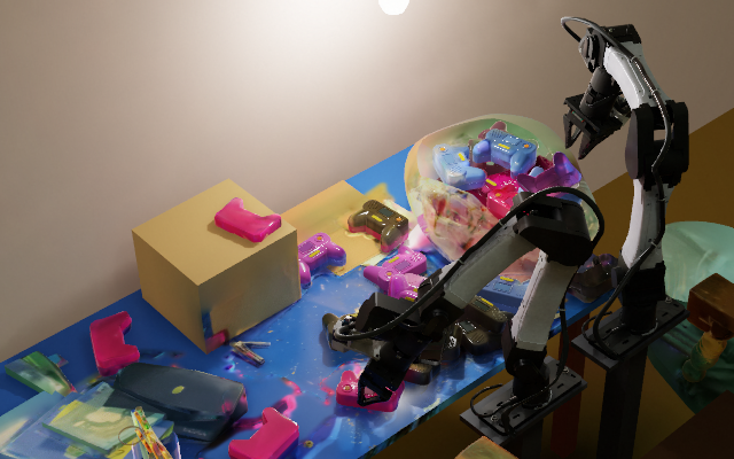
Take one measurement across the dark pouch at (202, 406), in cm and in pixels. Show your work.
Physical size ~ 20.4 cm
Opposite edges: (130, 395), (246, 413)
Size in the image = sqrt((246 - 130)**2 + (413 - 395)**2) = 117 px
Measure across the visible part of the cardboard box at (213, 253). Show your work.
Physical size ~ 26.8 cm
Opposite edges: (182, 202), (256, 324)
Size in the image = sqrt((256 - 182)**2 + (324 - 202)**2) = 143 px
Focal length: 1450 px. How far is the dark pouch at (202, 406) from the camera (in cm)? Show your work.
Distance from the camera = focal length * physical size / size in the image = 1450 * 20.4 / 117 = 252.8 cm
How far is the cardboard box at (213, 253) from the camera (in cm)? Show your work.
Distance from the camera = focal length * physical size / size in the image = 1450 * 26.8 / 143 = 271.7 cm
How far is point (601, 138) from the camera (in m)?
2.707
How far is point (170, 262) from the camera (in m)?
2.599
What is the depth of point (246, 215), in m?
2.673
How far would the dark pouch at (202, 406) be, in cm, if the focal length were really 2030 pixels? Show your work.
Distance from the camera = focal length * physical size / size in the image = 2030 * 20.4 / 117 = 353.9 cm
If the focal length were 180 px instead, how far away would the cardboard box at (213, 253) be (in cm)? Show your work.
Distance from the camera = focal length * physical size / size in the image = 180 * 26.8 / 143 = 33.7 cm
